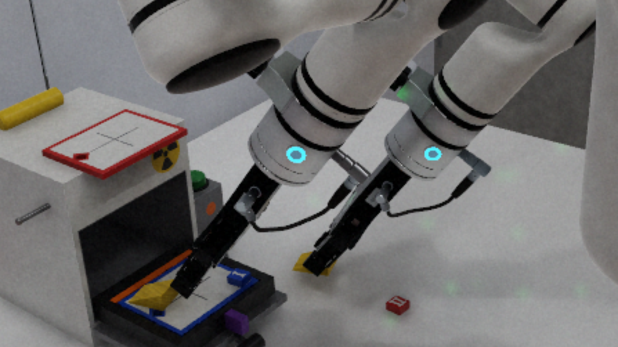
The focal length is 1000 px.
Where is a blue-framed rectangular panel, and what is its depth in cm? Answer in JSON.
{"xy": [177, 314], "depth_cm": 85.9}
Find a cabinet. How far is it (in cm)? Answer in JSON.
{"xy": [83, 232], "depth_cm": 103.2}
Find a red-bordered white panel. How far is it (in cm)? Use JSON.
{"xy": [101, 148], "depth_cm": 85.6}
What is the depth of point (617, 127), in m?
0.458
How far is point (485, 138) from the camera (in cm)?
118.9
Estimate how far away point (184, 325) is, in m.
0.844
